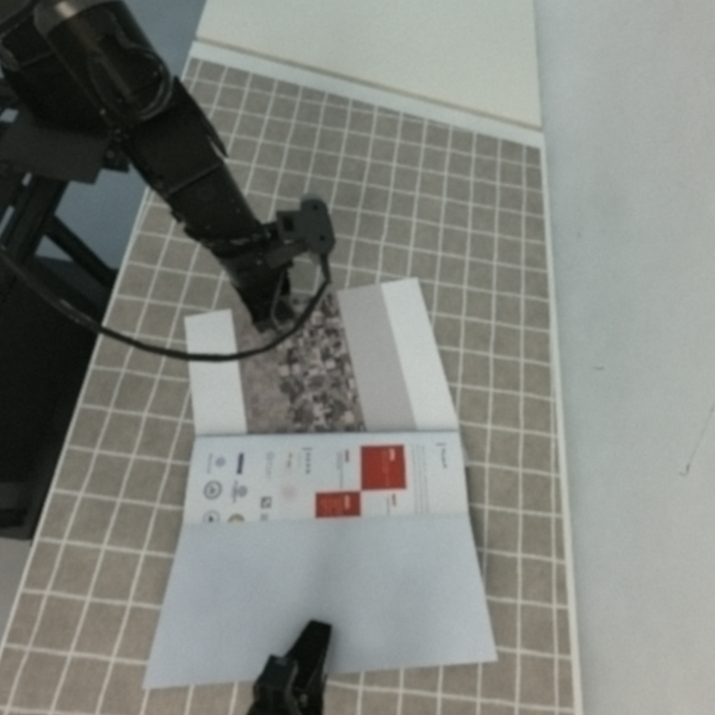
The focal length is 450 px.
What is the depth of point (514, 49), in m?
0.765
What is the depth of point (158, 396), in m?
0.504
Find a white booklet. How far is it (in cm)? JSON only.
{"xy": [252, 505], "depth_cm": 45.8}
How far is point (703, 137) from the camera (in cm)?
36.5
